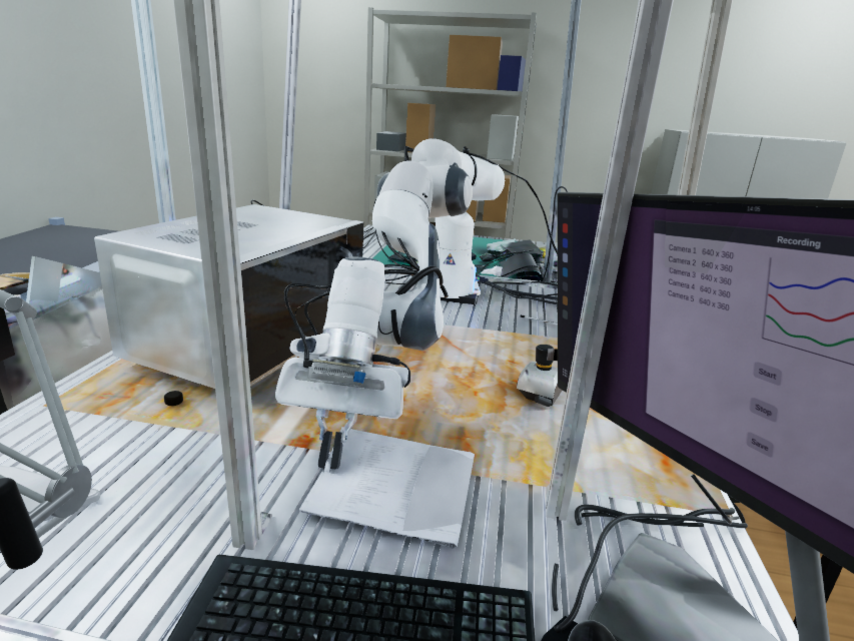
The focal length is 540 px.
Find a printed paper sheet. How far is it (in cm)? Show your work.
Location: (435, 489)
Edge pixels: (325, 467), (465, 501)
Apparent span = √((465 - 325)² + (501 - 467)²) = 144 px
Real span ≈ 21.7 cm
Depth = focal length · real span / apparent span = 540 · 21.7 / 144 = 81.4 cm
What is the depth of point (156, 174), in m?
1.277
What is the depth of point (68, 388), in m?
1.024
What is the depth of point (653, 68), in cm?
54.8
